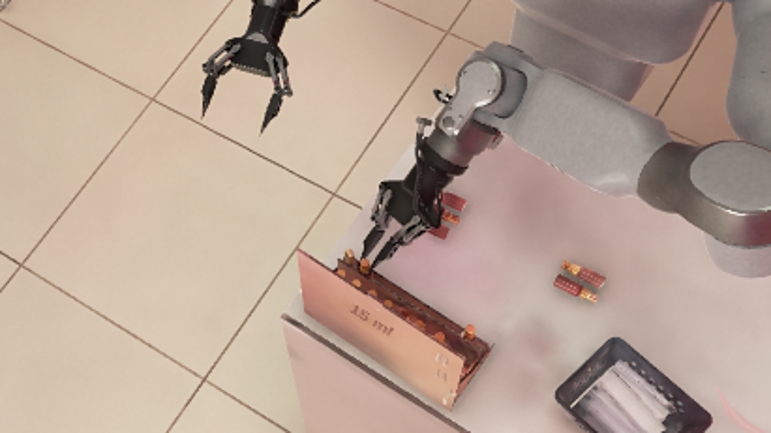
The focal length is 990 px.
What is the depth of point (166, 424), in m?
2.165
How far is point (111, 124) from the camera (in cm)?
250.6
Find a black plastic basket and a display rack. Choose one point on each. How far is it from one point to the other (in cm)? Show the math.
Black plastic basket: pixel (681, 426), depth ≈ 127.1 cm
Display rack: pixel (400, 349), depth ≈ 126.2 cm
Difference across the image ≈ 37.6 cm
Depth difference = 127.1 − 126.2 = 0.9 cm
Distance = √(difference across the image² + depth difference²) = √(37.6² + 0.9²) = 37.6 cm
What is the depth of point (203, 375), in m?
2.202
